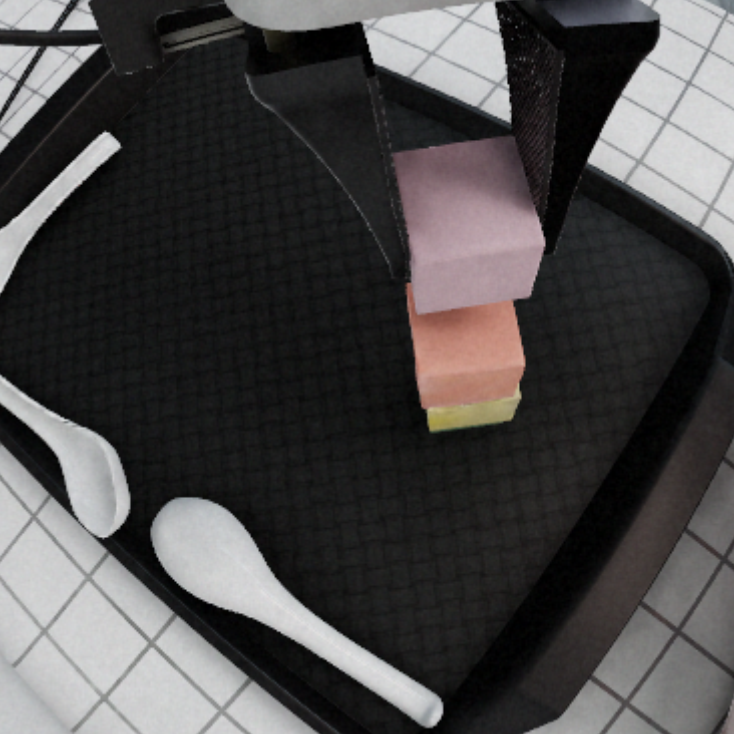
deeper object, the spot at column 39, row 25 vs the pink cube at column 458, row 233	spot at column 39, row 25
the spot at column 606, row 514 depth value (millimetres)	268
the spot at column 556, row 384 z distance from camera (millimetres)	306
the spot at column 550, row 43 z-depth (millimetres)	119
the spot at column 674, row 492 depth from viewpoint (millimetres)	256
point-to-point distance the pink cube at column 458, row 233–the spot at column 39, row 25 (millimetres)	471
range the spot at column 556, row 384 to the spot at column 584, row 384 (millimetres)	14
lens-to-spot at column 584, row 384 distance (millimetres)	305
